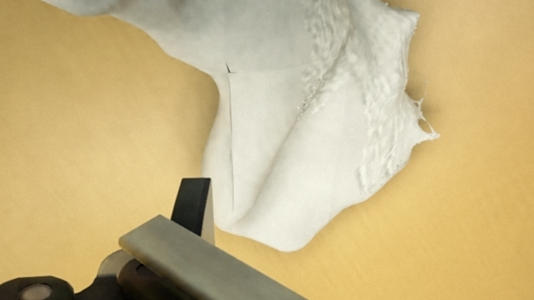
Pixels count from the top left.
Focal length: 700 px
To center the point at column 109, row 241 on the gripper's axis, what sideways and vertical motion is required?
99 mm to the left / 81 mm down.
Tell me the along-axis distance from the gripper's tips to the point at column 109, row 241.
About 114 mm.
Compute the lateral displacement of the point at column 454, row 125 from the center of the fingertips.
50 mm to the right.
Determine the lateral and vertical displacement of the end effector required to align it with the point at column 286, row 206 in the tool frame.
21 mm to the left / 52 mm down.
